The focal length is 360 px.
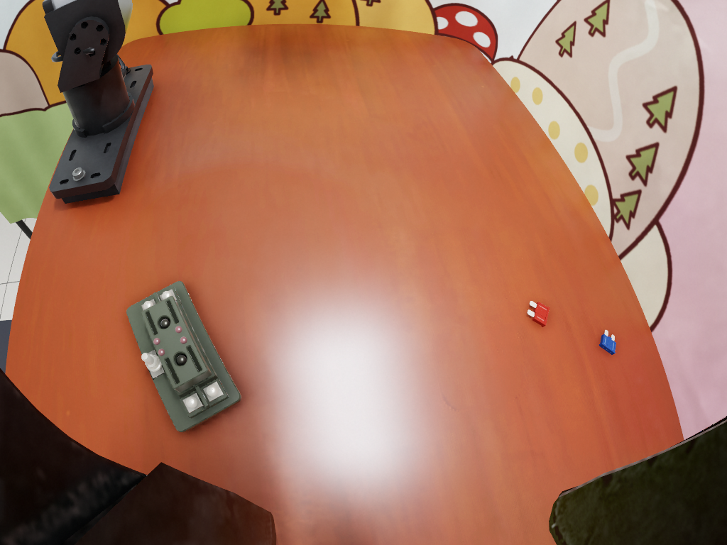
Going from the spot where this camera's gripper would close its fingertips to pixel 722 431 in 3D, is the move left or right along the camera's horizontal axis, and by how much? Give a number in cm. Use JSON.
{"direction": "right", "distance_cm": 3.5}

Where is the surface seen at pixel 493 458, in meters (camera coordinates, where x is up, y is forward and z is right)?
(-0.132, 0.220, 0.092)

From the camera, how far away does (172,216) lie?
0.27 meters

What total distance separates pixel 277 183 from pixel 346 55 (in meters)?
0.26

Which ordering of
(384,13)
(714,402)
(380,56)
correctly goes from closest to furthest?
1. (714,402)
2. (380,56)
3. (384,13)

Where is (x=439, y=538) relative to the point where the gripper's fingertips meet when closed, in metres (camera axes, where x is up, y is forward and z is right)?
(-0.120, 0.119, 0.037)

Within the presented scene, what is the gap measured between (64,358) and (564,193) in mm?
515

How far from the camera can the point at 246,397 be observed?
0.22m

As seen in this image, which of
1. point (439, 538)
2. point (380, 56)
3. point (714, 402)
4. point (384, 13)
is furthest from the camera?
point (384, 13)

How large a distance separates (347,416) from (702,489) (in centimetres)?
21.1

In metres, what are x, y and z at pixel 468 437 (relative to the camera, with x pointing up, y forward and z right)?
(-0.115, 0.226, 0.073)

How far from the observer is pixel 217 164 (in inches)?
11.95

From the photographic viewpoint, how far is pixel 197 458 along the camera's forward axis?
19.0 centimetres

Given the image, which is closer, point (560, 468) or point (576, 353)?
point (560, 468)

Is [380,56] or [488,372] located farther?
[380,56]

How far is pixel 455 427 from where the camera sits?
0.23 metres

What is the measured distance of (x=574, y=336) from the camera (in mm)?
281

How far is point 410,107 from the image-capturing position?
15.55 inches

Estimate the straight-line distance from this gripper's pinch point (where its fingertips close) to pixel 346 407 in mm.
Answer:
160

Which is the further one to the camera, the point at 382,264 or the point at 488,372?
the point at 382,264

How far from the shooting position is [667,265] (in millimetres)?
274

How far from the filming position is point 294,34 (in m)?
0.45

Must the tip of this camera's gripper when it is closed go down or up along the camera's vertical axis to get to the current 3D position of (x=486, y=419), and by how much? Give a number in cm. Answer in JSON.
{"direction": "down", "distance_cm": 5.1}

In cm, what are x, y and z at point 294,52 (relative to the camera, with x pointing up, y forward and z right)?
(29.8, 42.3, -9.3)

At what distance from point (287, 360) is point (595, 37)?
1.502 feet

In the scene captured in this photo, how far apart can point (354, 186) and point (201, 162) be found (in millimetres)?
146

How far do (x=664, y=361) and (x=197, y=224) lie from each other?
47.8 centimetres
